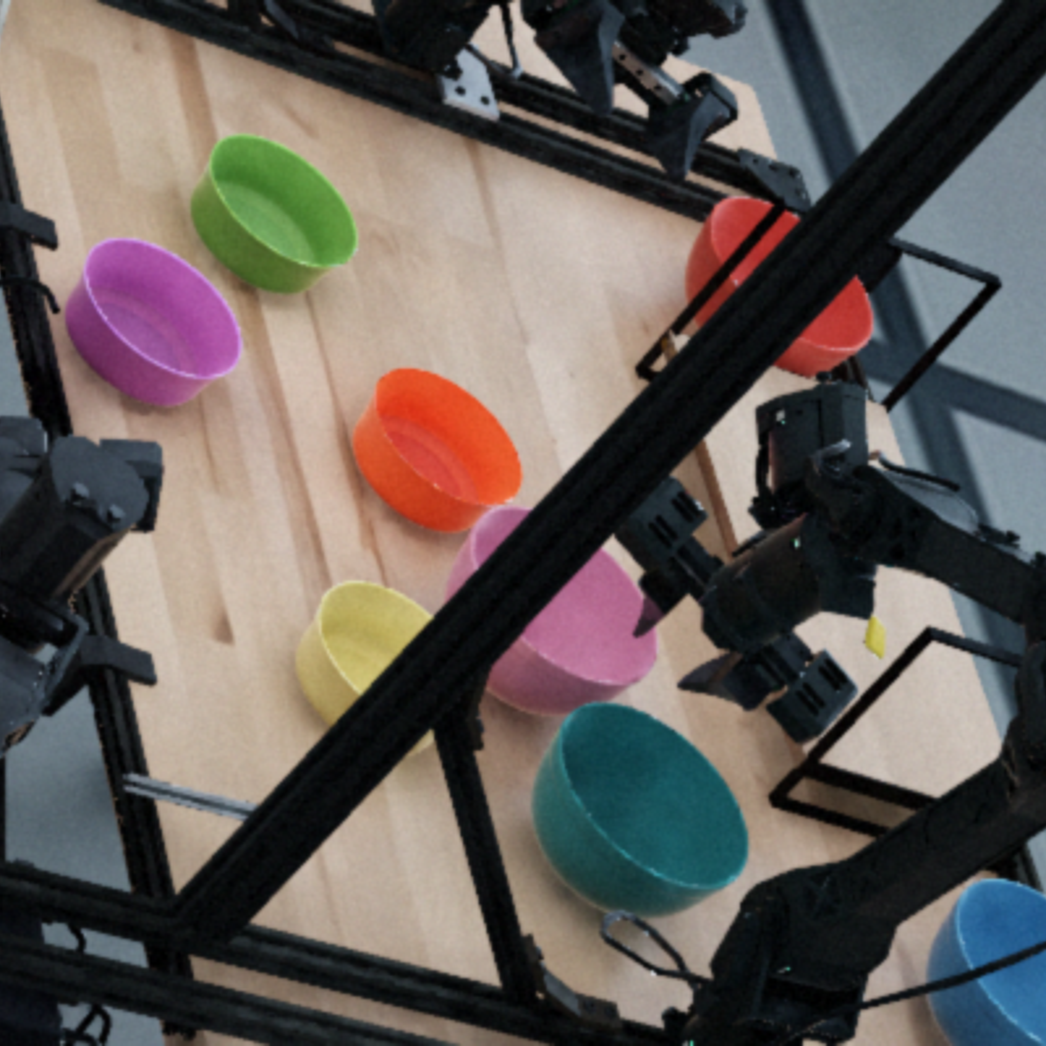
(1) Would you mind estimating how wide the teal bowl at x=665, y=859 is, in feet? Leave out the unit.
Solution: 0.5
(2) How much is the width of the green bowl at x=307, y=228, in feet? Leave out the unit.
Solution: 0.4
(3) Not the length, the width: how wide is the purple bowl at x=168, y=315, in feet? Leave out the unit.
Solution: 0.4
